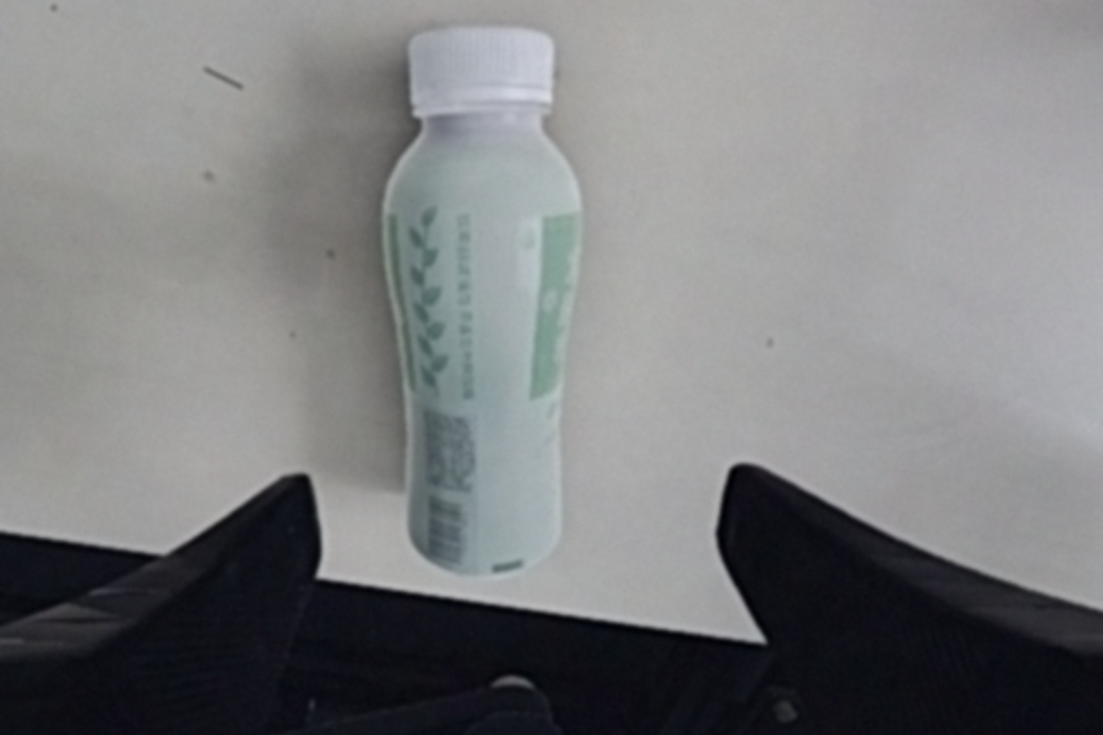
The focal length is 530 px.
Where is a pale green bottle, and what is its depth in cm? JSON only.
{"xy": [459, 230], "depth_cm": 14.1}
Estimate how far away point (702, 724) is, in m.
0.346
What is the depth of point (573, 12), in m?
0.171
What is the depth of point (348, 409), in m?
0.233
